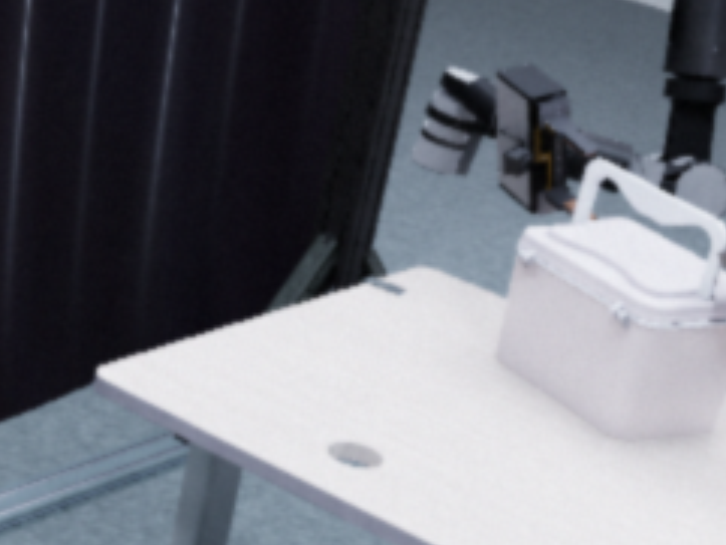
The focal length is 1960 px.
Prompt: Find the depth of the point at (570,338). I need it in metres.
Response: 1.95

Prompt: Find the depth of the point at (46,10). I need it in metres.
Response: 3.00

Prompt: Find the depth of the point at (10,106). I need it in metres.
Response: 2.94

